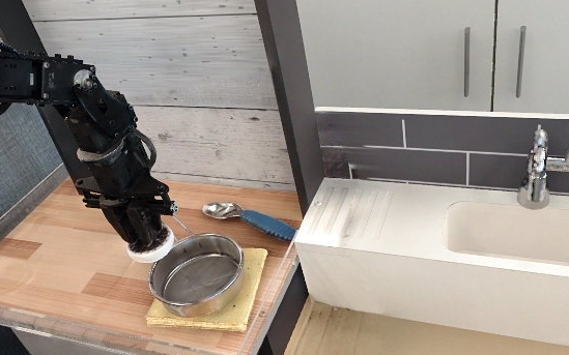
### Of the spot at pixel (x=124, y=196) and the blue handled spoon seen at (x=259, y=220), which lies nearer to the camera?
Of the spot at pixel (x=124, y=196) and the blue handled spoon seen at (x=259, y=220), the one in front from the camera's view is the spot at pixel (x=124, y=196).

### Tell me how far it is between the folded yellow cloth seen at (x=163, y=318) and the blue handled spoon seen at (x=259, y=220).
The blue handled spoon seen at (x=259, y=220) lies at a distance from the folded yellow cloth seen at (x=163, y=318) of about 14.9 centimetres.

### Would the spot at pixel (x=3, y=102) be more than 90 centimetres from the camera in this shot?
no

### How long would a straight line from the spot at pixel (x=183, y=327) to the silver metal pot seen at (x=199, y=260) be?
Measured in 3D, the distance from the spot at pixel (x=183, y=327) to the silver metal pot seen at (x=199, y=260) is 8.4 centimetres.

### Say the depth of the silver metal pot seen at (x=199, y=260).
From where the picture was taken, the silver metal pot seen at (x=199, y=260) is about 59.8 centimetres away.

### What's the depth of the folded yellow cloth seen at (x=163, y=318) in this frame?
From where the picture was taken, the folded yellow cloth seen at (x=163, y=318) is about 53.8 centimetres away.

